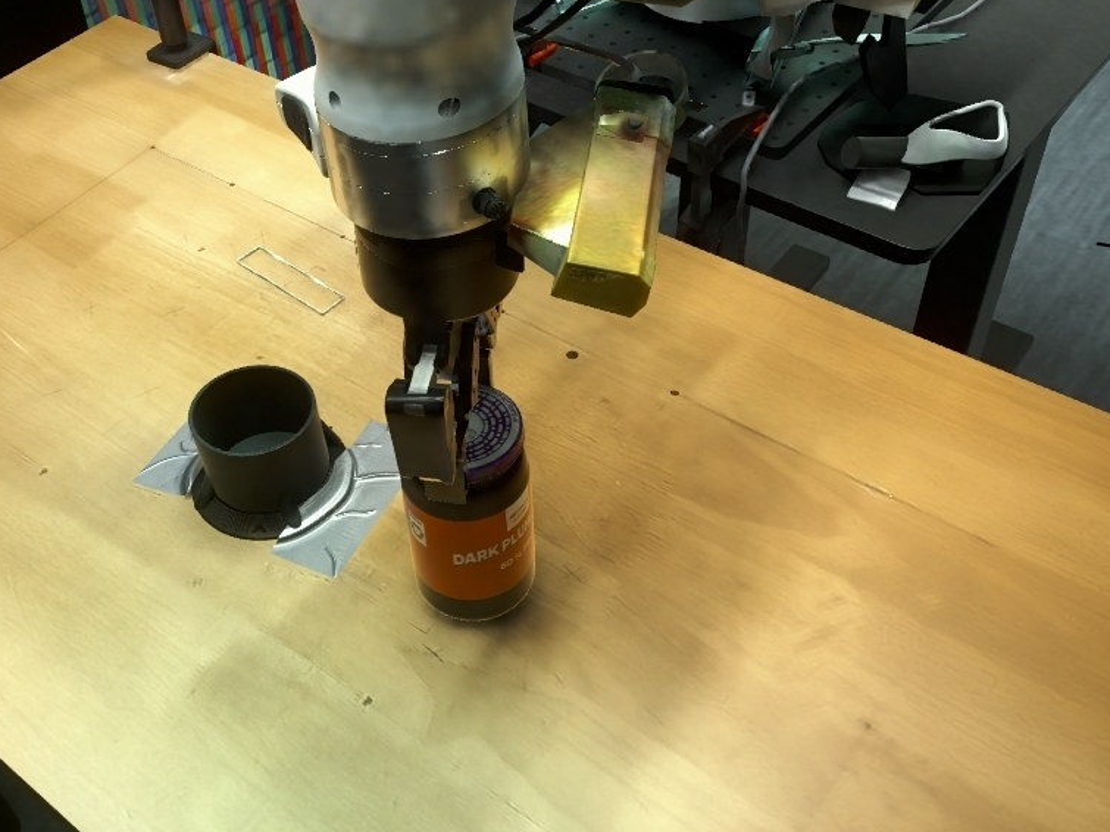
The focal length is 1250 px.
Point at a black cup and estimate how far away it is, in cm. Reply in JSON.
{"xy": [238, 463], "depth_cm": 75.3}
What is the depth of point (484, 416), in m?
0.663
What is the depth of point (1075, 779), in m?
0.634
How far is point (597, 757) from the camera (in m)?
0.663
